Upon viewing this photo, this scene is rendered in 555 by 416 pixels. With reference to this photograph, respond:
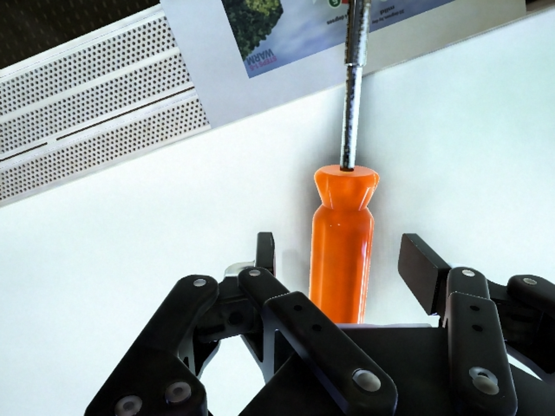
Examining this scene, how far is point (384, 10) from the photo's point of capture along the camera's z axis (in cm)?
29.9

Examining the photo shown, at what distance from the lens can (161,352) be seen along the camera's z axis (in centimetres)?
8.4

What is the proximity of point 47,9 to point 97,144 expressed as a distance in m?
0.742

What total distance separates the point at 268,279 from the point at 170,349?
0.132 feet

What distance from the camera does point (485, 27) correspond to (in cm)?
30.5

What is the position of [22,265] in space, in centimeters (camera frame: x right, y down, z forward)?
(-14.6, 3.3, 19.6)

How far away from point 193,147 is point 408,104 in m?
0.109

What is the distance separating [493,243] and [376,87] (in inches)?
4.37

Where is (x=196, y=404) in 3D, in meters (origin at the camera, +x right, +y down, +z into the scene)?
(-0.017, 0.041, 0.071)

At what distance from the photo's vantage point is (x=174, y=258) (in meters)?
0.195

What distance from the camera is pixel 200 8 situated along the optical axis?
299mm

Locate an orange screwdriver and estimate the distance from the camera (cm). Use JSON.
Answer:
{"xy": [346, 300], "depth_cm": 17.0}

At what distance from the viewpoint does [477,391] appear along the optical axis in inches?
2.73

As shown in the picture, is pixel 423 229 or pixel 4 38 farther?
pixel 4 38

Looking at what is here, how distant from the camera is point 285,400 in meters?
0.074

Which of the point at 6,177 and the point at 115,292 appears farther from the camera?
the point at 6,177

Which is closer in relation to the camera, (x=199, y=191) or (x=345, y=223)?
(x=345, y=223)

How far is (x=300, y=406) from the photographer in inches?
2.86
